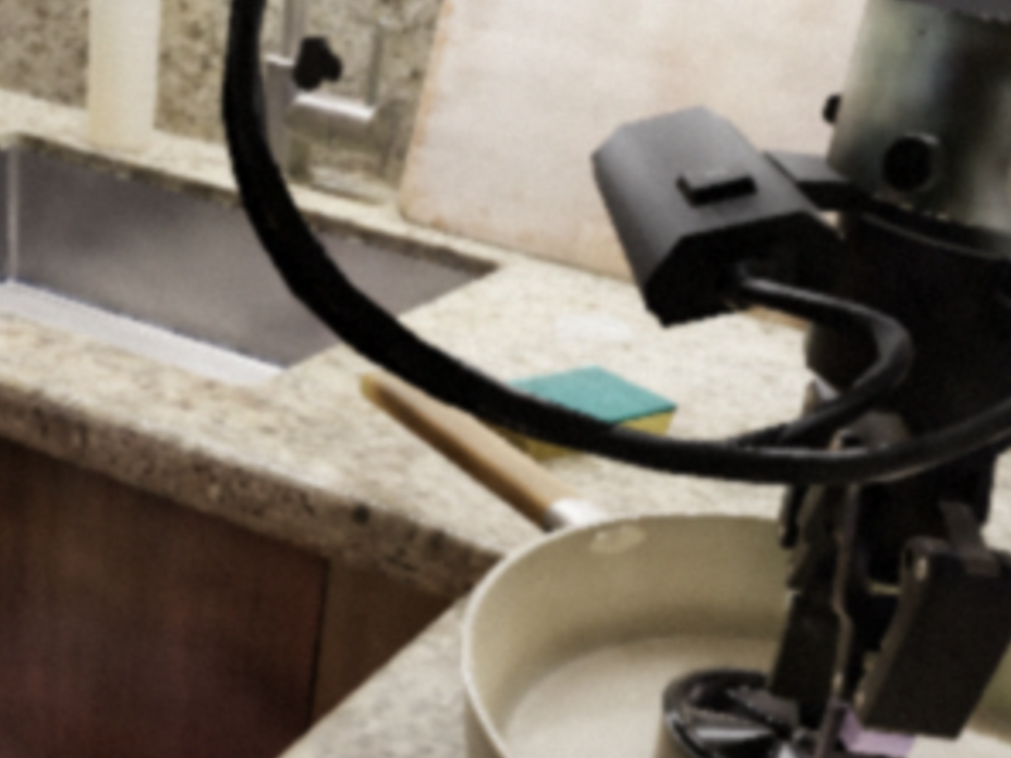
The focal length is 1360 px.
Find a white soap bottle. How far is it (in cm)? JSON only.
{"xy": [134, 5], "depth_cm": 120.6}
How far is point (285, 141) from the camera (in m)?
1.232
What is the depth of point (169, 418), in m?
0.732
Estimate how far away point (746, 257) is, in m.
0.297
